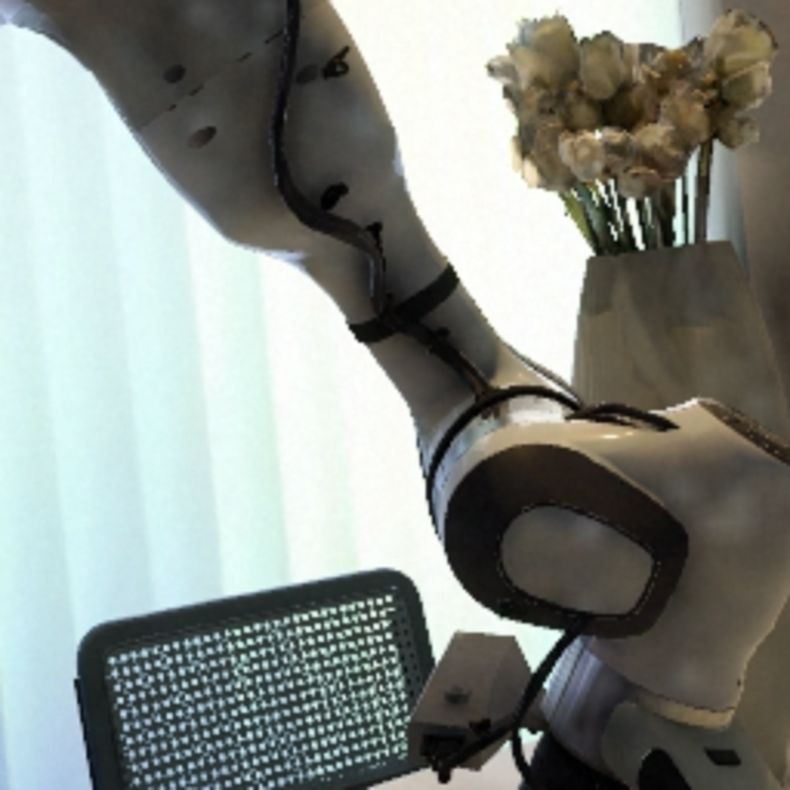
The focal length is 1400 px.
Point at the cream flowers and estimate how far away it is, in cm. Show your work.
Pixel: (671, 97)
Edge pixels: (515, 130), (758, 134)
Span in the image = √((758 − 515)² + (134 − 130)²) = 243 px
Physical span ≈ 19.6 cm
Depth = focal length × physical span ÷ span in the image = 1400 × 19.6 ÷ 243 = 112.9 cm
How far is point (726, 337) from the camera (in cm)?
113.4
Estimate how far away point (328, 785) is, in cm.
165.4
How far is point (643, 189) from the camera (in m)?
1.11
